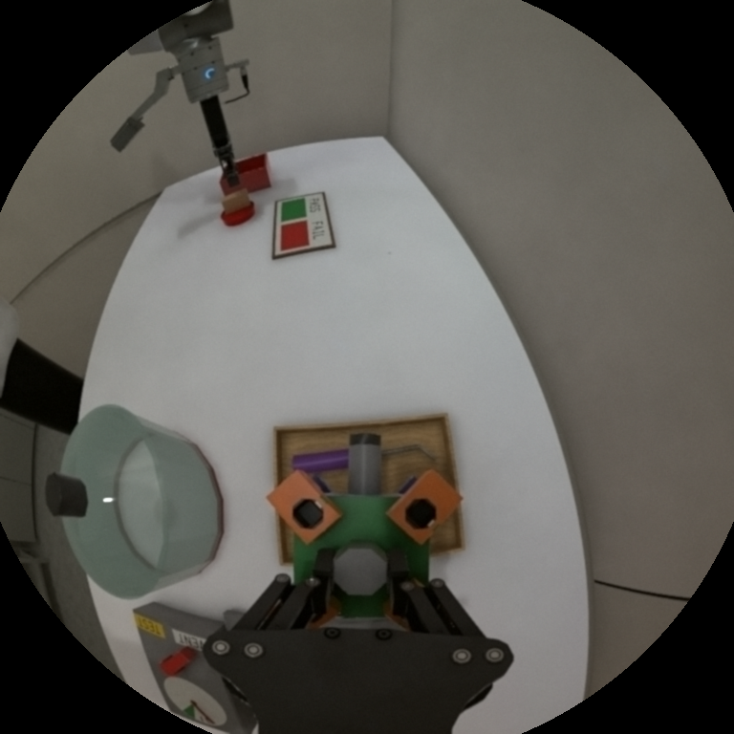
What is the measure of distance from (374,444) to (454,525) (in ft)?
0.379

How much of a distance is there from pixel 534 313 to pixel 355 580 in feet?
0.977

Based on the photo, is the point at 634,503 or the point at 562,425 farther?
the point at 562,425

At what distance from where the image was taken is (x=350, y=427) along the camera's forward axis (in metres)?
0.226

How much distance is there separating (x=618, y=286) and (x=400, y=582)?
24.4cm

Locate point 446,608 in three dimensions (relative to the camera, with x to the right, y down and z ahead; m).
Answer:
(0.028, 0.086, 0.068)

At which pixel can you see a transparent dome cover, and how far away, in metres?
(115,522), 0.104 metres

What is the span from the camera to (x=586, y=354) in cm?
19.6

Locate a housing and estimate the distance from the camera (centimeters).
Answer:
(291, 502), 11.5 centimeters

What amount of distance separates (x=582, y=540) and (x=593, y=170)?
351 millimetres

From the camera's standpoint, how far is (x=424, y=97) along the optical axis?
0.308 meters

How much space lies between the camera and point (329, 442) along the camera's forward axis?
22.8 centimetres

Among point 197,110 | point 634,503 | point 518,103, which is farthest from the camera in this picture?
point 197,110

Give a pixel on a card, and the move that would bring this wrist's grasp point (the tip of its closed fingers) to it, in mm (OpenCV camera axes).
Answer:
(311,224), offset (-78, -300, 242)

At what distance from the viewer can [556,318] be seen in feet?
0.751

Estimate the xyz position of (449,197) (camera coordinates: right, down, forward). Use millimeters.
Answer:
(135, -277, 375)

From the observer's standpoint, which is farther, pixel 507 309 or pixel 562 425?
pixel 507 309

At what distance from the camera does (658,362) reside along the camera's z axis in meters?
0.117

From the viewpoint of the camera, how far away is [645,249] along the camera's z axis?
0.108 m

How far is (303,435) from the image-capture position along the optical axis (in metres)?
0.231
